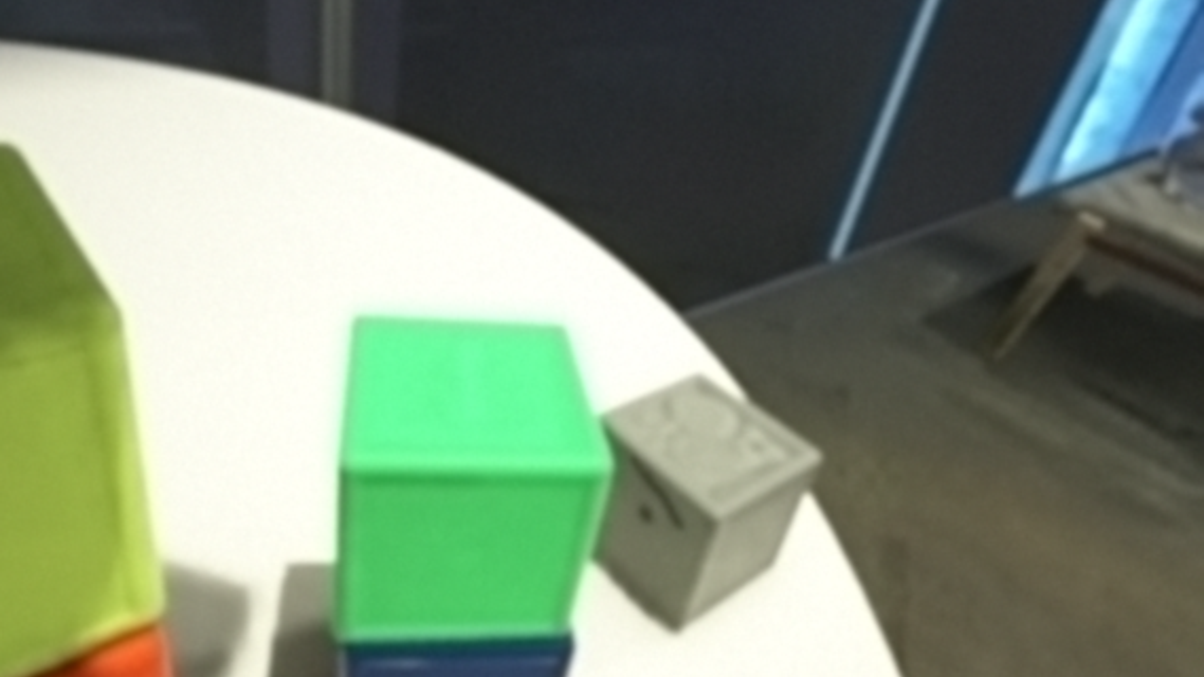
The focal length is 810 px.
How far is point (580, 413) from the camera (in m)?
0.167
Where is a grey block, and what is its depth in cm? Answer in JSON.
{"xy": [733, 493], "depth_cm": 23.2}
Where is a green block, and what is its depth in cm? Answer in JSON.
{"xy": [498, 534], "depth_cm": 16.2}
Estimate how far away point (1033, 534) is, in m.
1.390
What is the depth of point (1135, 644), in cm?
121.1
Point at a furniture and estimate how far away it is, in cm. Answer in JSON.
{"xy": [1186, 284], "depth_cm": 156.5}
